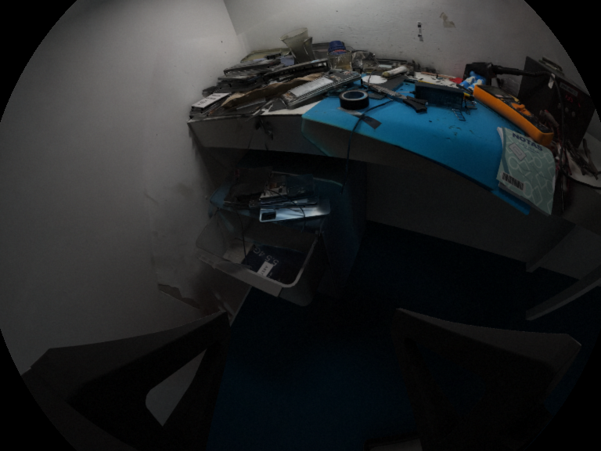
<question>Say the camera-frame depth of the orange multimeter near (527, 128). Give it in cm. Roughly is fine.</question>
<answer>20</answer>
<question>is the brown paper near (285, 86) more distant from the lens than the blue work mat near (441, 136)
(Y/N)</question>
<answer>Y</answer>
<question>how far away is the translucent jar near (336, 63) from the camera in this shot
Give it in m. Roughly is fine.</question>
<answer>0.44</answer>
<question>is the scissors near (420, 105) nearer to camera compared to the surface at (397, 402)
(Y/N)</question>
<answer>Y</answer>
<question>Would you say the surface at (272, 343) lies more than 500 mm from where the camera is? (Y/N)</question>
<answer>Y</answer>
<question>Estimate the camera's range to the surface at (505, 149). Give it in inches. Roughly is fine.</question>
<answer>8</answer>
